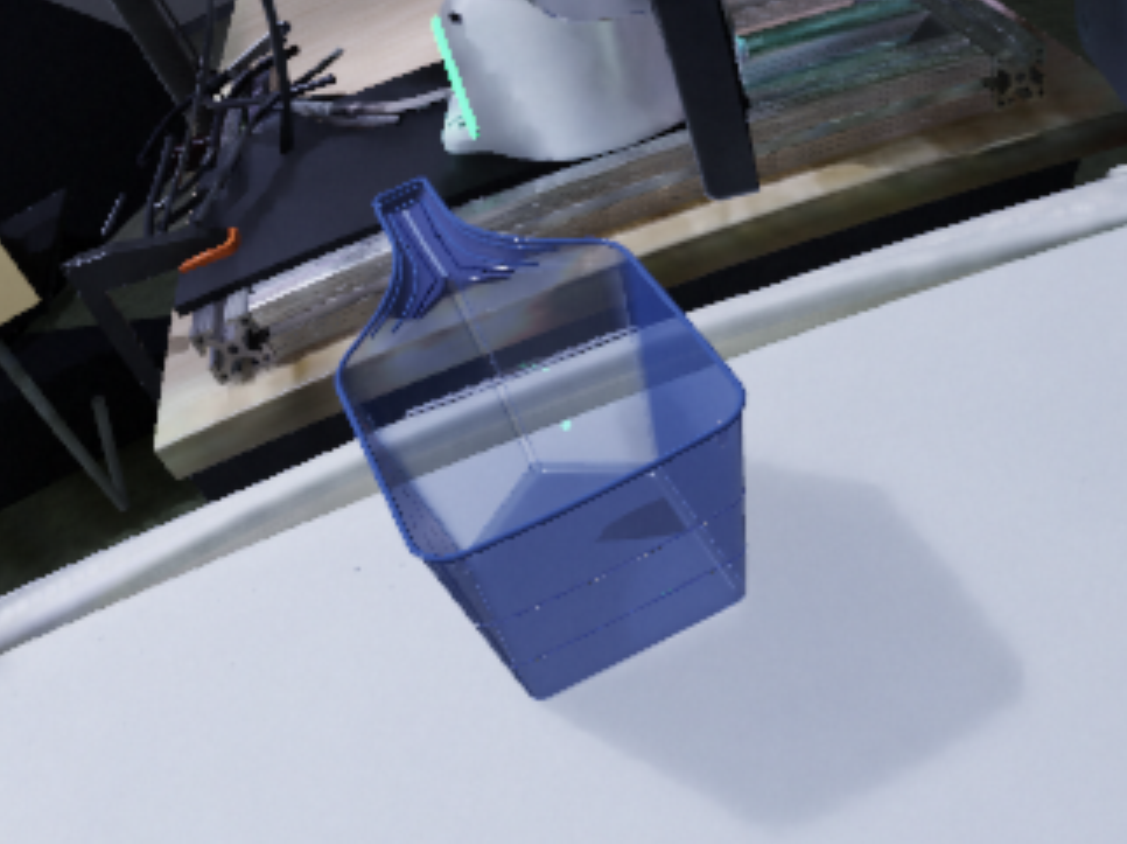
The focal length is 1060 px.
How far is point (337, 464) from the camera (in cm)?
31.9
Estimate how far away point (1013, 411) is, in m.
0.246
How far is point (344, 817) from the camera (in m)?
0.221
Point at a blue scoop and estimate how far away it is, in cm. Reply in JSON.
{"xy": [624, 439], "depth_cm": 25.8}
